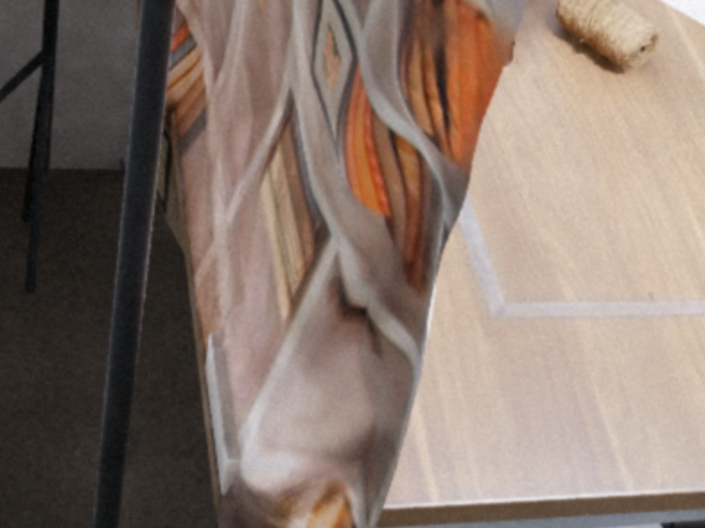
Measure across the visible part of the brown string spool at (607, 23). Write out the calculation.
Real span ≈ 6.3 cm
Edges: (590, 46), (623, 3)
Span in pixels = √((623 - 590)² + (46 - 3)²) = 54 px
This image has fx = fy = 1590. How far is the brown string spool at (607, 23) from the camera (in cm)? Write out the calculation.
Distance from the camera = focal length · real span / span in pixels = 1590 · 6.3 / 54 = 185.5 cm
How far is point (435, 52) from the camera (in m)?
0.90
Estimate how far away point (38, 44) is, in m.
2.64
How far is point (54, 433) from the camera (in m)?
2.33
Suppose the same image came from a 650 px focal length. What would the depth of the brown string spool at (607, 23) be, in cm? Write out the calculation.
Distance from the camera = focal length · real span / span in pixels = 650 · 6.3 / 54 = 75.8 cm
